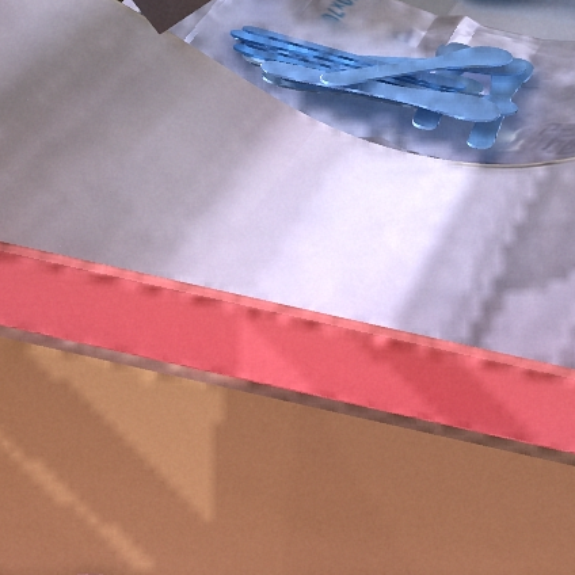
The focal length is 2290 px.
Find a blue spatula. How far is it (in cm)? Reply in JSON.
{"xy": [461, 105], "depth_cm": 113.2}
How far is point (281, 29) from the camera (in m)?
1.209
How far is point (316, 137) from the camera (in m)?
1.106
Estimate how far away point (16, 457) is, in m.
0.690
